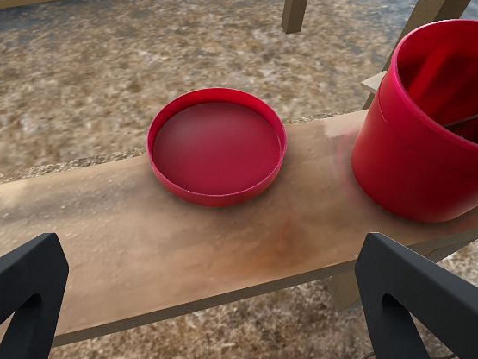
The red plastic lid — depth?
A. 140 mm
B. 297 mm
B
What does the red plastic lid measure across?
A. 176 mm
B. 122 mm
B
